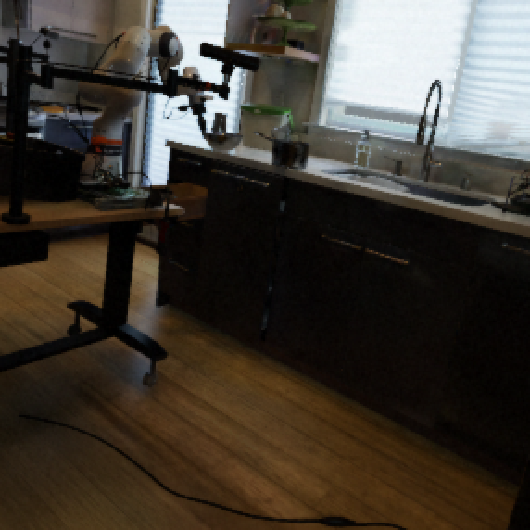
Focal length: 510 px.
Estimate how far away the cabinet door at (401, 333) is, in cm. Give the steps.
Real size ≈ 39.9 cm
Opposite edges: (350, 321), (453, 346)
Size in the image = √((453 − 350)² + (346 − 321)²) = 106 px
Depth = focal length × real size ÷ size in the image = 510 × 39.9 ÷ 106 = 192.0 cm
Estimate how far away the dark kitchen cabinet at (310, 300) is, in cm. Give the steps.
Real size ≈ 62.1 cm
Opposite edges: (299, 361), (325, 224)
Size in the image = √((325 − 299)² + (361 − 224)²) = 139 px
Depth = focal length × real size ÷ size in the image = 510 × 62.1 ÷ 139 = 227.8 cm
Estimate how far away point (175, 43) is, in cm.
203.6
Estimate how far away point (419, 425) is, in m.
1.984
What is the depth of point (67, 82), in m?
3.966
